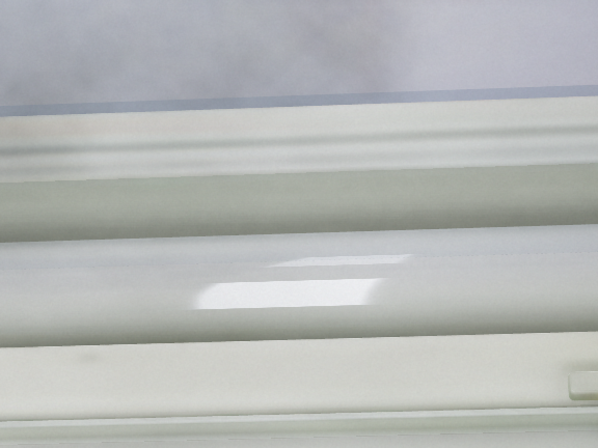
**Question:** What depth would a depth sensor at the camera report for point (261, 291) in centimeters?
**Answer:** 49.0 centimetres

**Question:** I'd like to know the distance between point (261, 291) and point (59, 334). Measure in centimeters.
**Answer:** 5.0 centimetres

**Question:** What distance is point (30, 390) from the camera at in centimeters?
**Answer:** 46.5 centimetres

